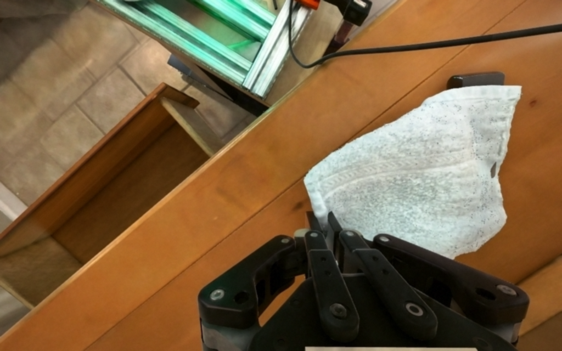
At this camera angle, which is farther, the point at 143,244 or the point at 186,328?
the point at 186,328

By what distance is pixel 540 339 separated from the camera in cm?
22.6

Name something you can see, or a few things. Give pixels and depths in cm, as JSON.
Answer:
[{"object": "white towel", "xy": [424, 179], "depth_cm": 17.4}, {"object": "black remote control", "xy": [482, 79], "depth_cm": 19.9}]

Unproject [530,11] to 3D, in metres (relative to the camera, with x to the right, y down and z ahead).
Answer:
(0.268, -0.176, 0.216)

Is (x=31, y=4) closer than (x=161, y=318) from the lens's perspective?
No

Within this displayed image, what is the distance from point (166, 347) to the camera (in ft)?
0.910

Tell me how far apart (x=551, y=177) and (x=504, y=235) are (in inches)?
3.46

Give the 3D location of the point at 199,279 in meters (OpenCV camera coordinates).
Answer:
(-0.106, 0.136, 0.261)

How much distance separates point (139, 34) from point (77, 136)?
0.622 m

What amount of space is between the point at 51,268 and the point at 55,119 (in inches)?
40.03

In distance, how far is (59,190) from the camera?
360 millimetres

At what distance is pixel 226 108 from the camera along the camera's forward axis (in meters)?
1.060

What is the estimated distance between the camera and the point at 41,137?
3.504 feet

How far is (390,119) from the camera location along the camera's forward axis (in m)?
0.232

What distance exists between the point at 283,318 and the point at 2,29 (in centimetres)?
180.3

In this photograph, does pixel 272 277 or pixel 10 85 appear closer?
pixel 272 277

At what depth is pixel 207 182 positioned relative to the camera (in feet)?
0.789

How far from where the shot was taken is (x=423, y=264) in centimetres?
9.8
